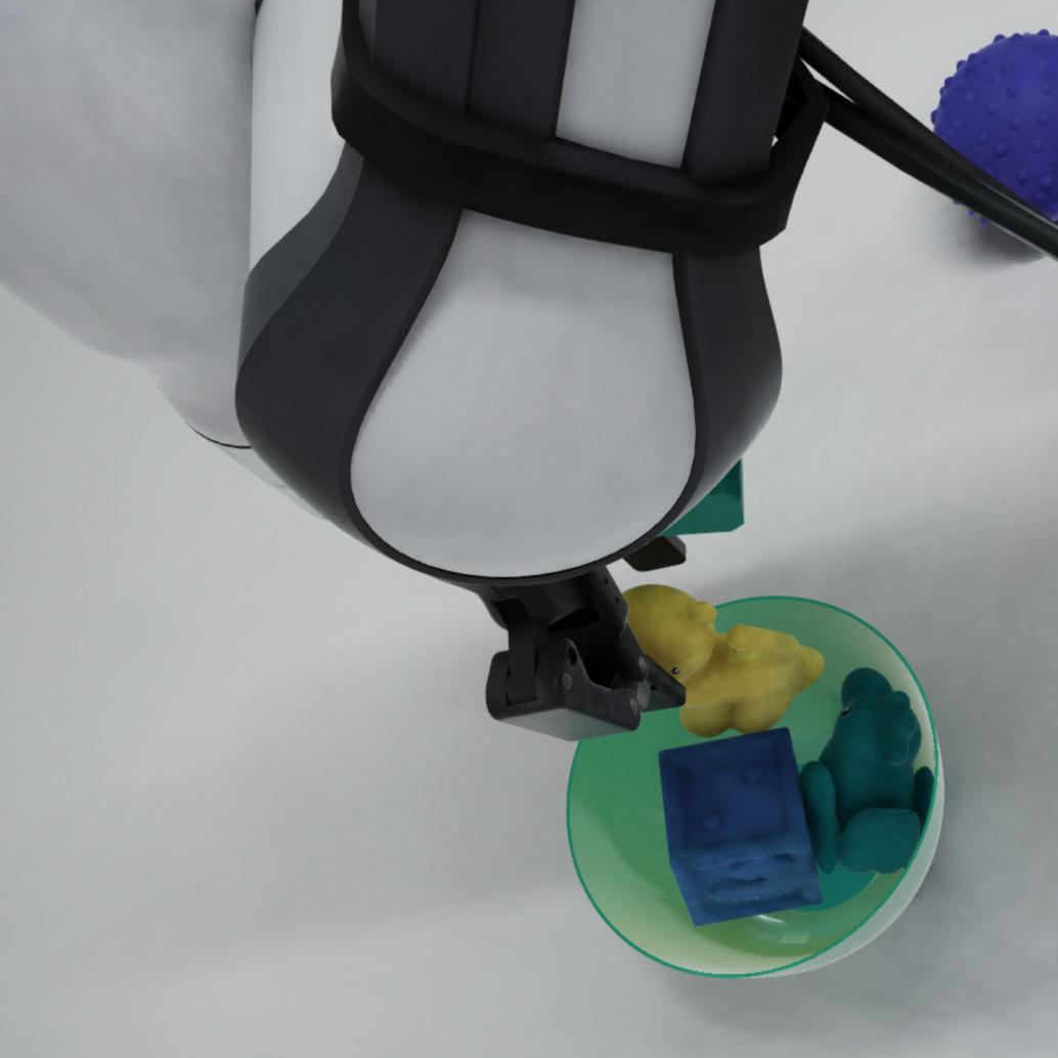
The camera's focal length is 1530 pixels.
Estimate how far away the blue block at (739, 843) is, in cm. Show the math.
Actual span ≈ 7.3 cm
Edges: (719, 739), (753, 915)
Span in pixels = √((753 - 719)² + (915 - 739)²) = 179 px
Depth = focal length × actual span / span in pixels = 1530 × 7.3 / 179 = 62.4 cm
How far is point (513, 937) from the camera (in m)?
0.692
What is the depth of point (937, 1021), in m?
0.596
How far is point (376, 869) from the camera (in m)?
0.739
